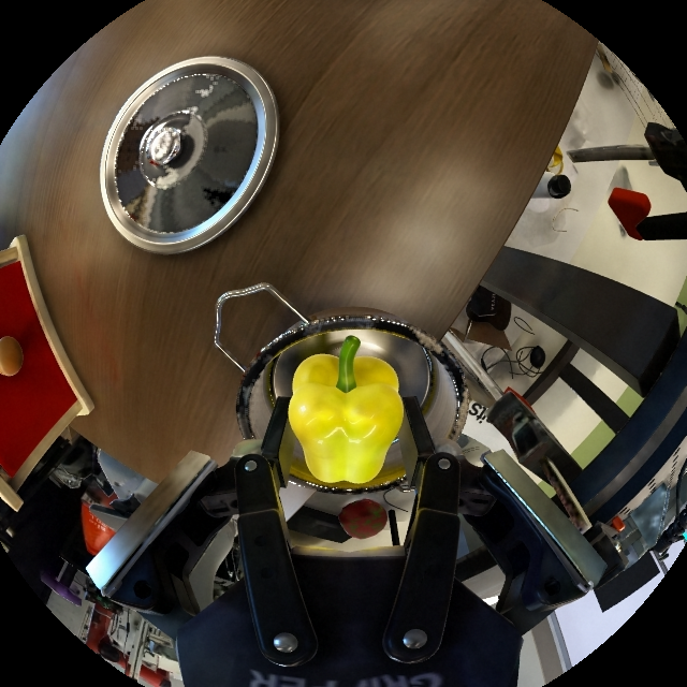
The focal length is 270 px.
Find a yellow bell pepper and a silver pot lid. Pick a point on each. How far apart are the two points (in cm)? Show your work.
Yellow bell pepper: at (356, 425), depth ≈ 8.9 cm
Silver pot lid: at (167, 137), depth ≈ 7.1 cm
Gap across the image ≈ 13.2 cm
Depth gap = 8.9 - 7.1 = 1.8 cm
Straight-line distance = sqrt(gap across the image^2 + depth gap^2) = sqrt(13.2^2 + 1.8^2) = 13.3 cm
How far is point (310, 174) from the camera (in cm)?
9.4
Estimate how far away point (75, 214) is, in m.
0.09
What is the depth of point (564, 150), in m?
0.58
